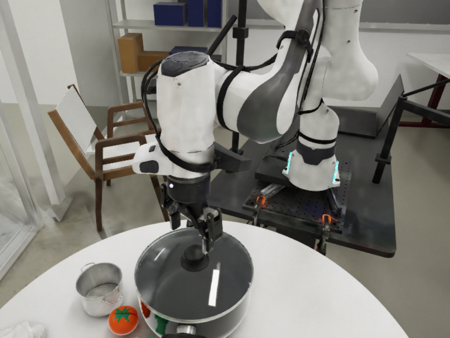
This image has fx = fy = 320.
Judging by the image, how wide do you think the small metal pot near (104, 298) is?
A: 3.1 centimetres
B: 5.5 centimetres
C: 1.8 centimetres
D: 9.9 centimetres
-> D
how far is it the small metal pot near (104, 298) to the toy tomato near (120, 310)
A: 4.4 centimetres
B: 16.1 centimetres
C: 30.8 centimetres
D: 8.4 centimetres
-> A
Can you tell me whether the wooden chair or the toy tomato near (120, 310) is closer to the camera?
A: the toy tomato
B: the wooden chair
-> A
